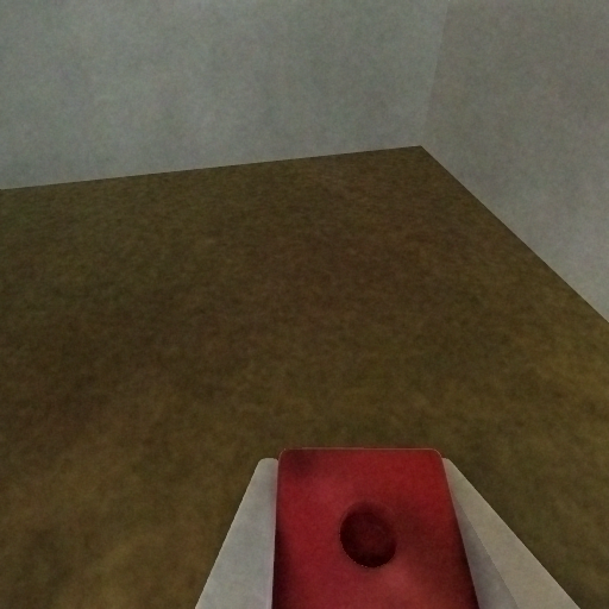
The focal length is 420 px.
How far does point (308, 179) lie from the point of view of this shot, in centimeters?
It's 29.8 centimeters away.
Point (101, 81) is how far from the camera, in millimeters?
Somewhere near 258 millimeters.
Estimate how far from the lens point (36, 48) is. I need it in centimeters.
It's about 24.0 centimeters away.
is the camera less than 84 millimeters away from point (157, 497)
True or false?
false
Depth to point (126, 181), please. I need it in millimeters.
It's roughly 295 millimeters from the lens.
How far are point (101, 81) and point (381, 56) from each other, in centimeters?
Straight line: 18.0 centimeters.
